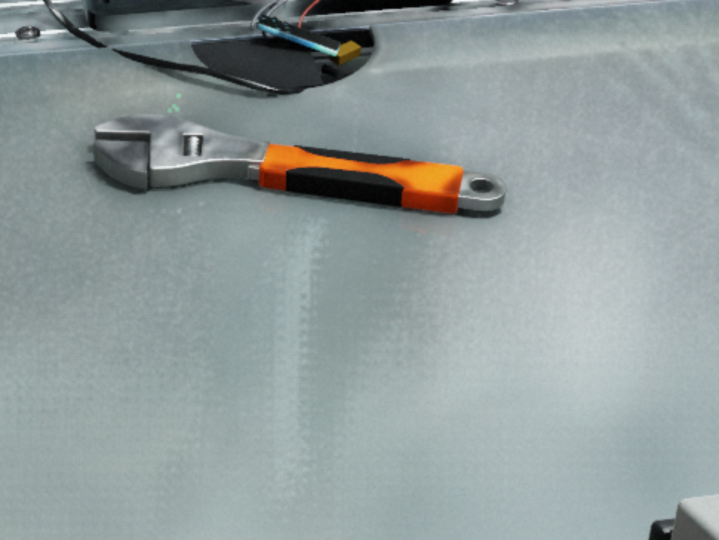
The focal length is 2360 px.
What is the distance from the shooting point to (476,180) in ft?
3.70

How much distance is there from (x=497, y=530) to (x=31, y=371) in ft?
0.71

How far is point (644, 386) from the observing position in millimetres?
1031

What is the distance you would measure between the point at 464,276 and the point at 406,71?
17.2 centimetres

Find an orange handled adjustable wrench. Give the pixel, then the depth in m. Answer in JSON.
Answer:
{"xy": [175, 159], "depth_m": 1.126}

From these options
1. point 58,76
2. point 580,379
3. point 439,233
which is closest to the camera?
point 580,379

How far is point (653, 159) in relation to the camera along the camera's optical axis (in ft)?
3.83

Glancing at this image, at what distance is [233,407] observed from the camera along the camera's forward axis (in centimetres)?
100.7

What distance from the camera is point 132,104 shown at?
118.4 centimetres

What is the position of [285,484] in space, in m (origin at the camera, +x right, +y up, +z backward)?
(-0.031, -0.088, -0.971)

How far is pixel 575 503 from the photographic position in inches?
38.19

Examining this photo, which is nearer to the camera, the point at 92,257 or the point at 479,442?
the point at 479,442

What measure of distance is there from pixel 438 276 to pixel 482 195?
0.06 metres

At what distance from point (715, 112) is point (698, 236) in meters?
0.11

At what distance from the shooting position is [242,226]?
1109mm

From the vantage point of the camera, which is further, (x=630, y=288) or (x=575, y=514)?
(x=630, y=288)

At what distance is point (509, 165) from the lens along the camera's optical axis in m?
1.16

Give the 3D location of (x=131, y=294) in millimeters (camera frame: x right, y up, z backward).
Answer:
(-103, -11, -1064)
